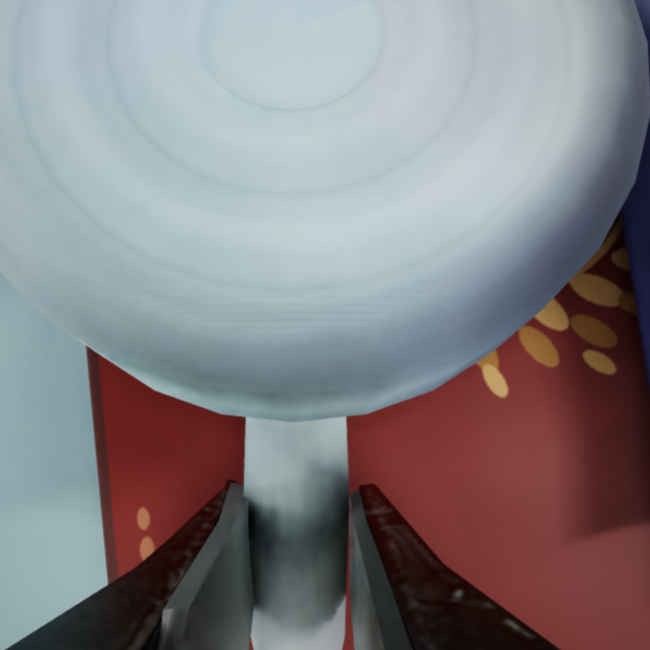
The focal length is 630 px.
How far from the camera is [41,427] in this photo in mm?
178

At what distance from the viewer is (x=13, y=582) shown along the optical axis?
0.615ft

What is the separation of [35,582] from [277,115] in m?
0.18

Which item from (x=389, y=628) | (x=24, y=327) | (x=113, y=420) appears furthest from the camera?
(x=24, y=327)

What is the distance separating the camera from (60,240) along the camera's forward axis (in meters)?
0.06

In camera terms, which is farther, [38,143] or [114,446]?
[114,446]

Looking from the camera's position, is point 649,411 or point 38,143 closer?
point 38,143

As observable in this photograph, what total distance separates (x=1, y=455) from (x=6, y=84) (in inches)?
5.66

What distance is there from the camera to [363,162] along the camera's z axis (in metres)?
0.06

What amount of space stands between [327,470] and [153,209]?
0.161 feet

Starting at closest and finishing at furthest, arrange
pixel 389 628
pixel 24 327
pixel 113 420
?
pixel 389 628, pixel 113 420, pixel 24 327

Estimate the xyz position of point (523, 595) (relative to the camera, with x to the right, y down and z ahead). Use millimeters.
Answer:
(42, 58, 136)

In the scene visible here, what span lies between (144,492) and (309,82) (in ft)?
0.30

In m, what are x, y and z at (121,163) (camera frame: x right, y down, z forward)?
(-0.020, -0.016, 0.060)

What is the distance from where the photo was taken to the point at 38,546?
18.5cm

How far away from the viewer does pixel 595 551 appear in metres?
0.14

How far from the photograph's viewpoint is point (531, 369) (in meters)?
0.12

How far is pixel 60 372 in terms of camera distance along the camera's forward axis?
0.17 metres

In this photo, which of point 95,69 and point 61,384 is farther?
point 61,384

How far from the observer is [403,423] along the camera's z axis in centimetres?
12.7

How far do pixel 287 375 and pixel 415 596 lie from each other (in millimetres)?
25

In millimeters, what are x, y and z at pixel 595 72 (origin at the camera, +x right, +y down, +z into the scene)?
(28, -26, 65)
